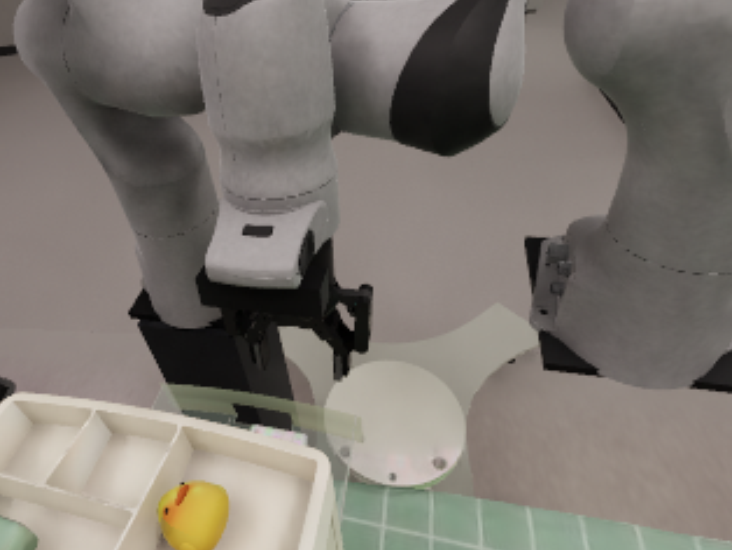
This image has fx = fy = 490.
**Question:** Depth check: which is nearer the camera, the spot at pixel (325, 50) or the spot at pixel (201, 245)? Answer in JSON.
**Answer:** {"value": "spot at pixel (325, 50)"}

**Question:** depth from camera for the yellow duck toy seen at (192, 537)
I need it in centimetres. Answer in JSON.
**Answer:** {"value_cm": 22.8}

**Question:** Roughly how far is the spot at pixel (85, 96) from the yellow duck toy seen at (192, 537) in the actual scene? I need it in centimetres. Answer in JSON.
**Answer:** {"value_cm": 38.9}

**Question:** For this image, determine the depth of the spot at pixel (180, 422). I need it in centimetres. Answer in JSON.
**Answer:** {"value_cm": 26.8}

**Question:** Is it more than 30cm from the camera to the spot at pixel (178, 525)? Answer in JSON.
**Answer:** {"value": false}

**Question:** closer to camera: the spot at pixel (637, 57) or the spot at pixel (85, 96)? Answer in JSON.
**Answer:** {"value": "spot at pixel (637, 57)"}

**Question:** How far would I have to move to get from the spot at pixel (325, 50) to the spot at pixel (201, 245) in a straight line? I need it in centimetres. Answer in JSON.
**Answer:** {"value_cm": 31.3}

